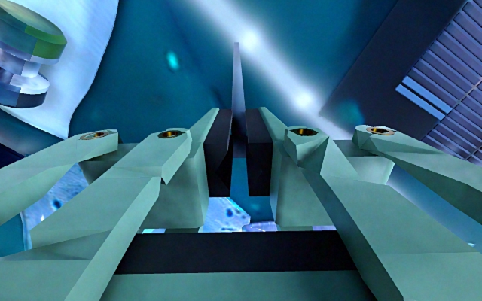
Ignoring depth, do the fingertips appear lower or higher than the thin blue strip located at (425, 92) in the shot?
lower
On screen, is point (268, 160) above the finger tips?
no
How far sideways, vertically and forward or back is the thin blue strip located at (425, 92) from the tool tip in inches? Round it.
6 right; 1 up; 2 forward
